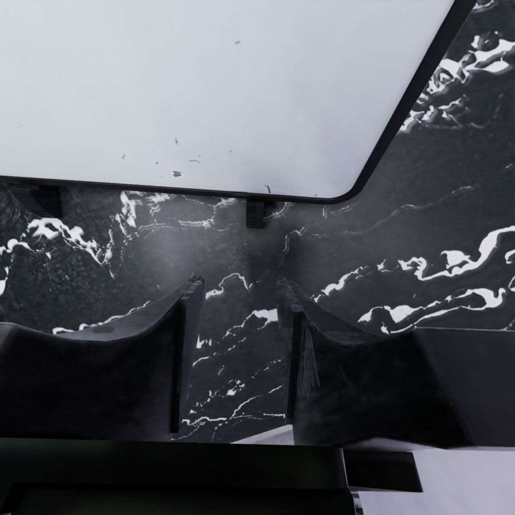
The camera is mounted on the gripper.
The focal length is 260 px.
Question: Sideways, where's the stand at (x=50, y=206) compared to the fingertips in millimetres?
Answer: Left by 150 mm.

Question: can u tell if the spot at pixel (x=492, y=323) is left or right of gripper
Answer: Right.

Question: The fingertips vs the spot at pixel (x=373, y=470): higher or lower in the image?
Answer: Higher.

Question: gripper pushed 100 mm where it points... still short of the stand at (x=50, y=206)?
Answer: Nope.

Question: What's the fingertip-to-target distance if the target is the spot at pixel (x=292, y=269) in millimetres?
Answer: 89 mm.

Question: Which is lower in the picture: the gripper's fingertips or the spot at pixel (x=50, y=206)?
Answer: The gripper's fingertips.

